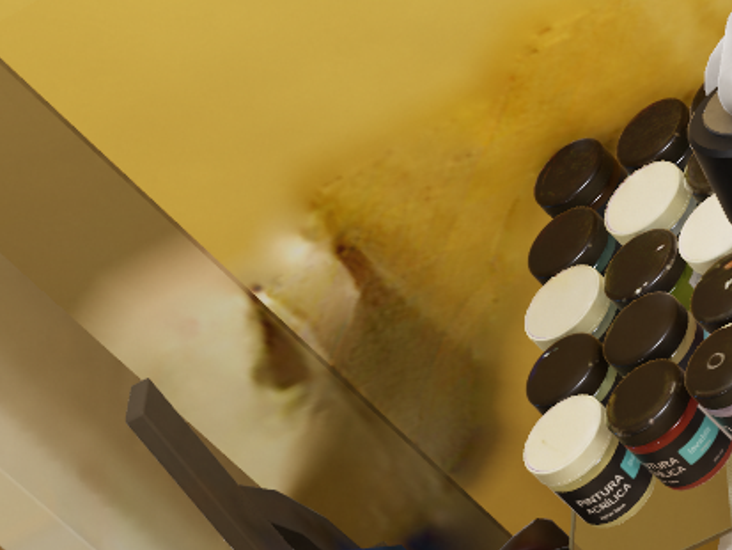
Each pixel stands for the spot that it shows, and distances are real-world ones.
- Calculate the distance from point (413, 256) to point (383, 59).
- I'd say 0.7ft.
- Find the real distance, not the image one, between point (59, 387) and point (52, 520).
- 0.5ft
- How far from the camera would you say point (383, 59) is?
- Estimated at 11.1ft.
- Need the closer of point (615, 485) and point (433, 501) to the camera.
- Point (615, 485).
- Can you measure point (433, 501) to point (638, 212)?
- I'd say 1.7ft.
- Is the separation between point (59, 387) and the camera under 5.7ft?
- No.
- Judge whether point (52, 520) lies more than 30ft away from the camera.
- No.
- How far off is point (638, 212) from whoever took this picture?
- 10.8ft.
